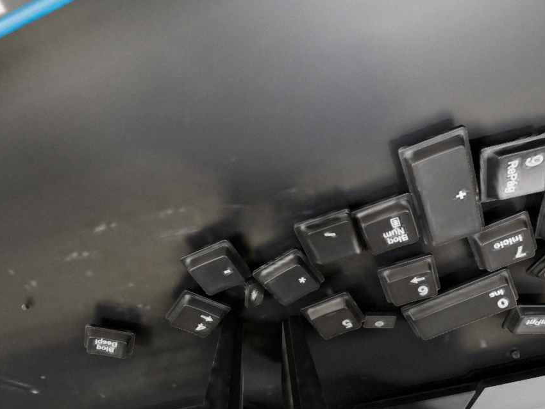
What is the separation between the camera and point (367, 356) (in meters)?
0.184

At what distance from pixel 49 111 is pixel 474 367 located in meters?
0.186

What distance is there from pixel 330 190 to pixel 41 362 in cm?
13.9

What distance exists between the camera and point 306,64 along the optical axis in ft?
0.383

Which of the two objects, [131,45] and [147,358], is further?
[147,358]

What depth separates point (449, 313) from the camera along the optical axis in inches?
6.14

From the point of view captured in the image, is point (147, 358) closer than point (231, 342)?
No

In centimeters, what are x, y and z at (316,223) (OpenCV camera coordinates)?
(1.3, 0.6, 13.7)

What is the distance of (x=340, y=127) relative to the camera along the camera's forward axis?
127 millimetres

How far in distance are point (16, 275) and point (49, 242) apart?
0.022 meters

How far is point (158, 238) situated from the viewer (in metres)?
0.146

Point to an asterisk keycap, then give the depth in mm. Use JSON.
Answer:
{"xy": [277, 273], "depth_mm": 145}

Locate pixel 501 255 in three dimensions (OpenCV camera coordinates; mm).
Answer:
(71, 16, 143)

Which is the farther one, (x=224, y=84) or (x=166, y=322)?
(x=166, y=322)

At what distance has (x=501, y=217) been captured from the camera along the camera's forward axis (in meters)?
0.140

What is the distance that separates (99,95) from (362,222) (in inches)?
3.20

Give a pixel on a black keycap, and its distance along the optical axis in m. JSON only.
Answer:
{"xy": [338, 231], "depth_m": 0.135}

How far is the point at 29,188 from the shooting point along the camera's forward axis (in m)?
0.134

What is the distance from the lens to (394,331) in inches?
6.91
